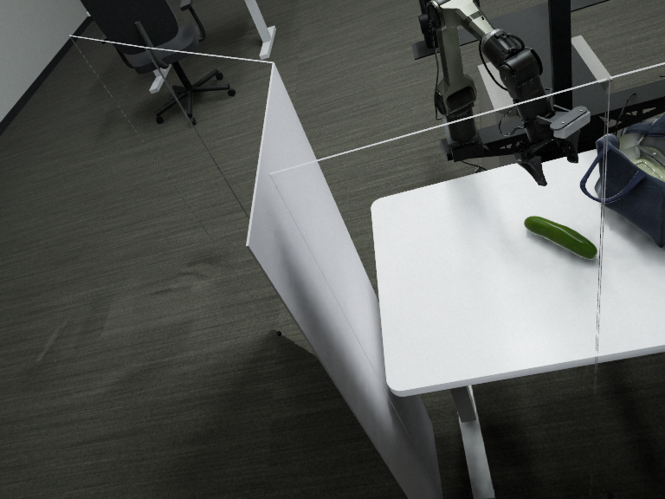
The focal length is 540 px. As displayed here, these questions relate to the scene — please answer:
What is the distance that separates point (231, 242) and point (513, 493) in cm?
178.1

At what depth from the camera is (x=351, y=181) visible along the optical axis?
2811mm

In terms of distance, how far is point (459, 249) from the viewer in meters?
1.27

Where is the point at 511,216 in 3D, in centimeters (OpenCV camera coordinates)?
(43.0, -8.0, 129.3)

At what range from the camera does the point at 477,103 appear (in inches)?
114.70

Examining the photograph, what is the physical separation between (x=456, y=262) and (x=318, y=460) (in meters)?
0.96

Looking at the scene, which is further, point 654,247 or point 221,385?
point 221,385

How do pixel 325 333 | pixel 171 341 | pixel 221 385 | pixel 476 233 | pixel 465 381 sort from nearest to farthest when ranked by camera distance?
pixel 325 333 → pixel 465 381 → pixel 476 233 → pixel 221 385 → pixel 171 341

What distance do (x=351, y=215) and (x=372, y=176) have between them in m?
0.28

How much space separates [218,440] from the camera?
2017 mm

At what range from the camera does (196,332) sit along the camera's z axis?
8.000 ft

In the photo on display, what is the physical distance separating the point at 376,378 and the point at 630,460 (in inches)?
37.55

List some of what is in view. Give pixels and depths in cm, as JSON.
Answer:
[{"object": "green cucumber", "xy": [576, 241], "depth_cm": 113.3}]

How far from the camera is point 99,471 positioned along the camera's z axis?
209.7 cm

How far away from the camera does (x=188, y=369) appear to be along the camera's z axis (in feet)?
7.56

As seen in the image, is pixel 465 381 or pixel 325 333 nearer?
pixel 325 333

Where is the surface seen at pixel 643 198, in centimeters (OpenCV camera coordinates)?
(60.8, -9.9, 105.1)

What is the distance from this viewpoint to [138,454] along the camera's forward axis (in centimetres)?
209.3
